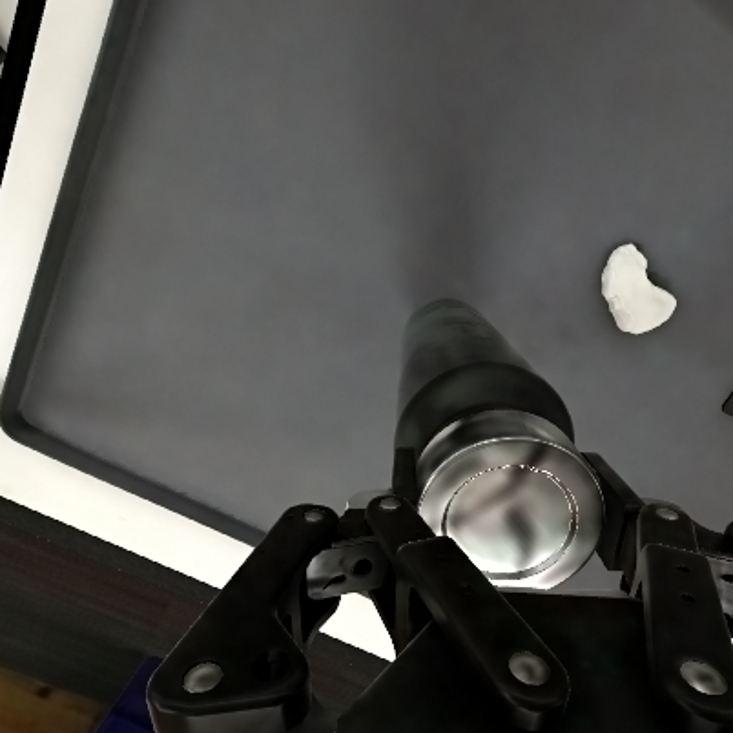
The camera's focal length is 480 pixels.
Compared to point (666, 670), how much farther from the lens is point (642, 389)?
Approximately 39.1 cm.
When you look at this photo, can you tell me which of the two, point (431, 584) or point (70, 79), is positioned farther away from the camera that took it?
Point (70, 79).
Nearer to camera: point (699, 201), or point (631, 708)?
Point (631, 708).
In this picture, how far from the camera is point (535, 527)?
Approximately 13.3 cm.
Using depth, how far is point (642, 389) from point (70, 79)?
Approximately 55.1 cm.
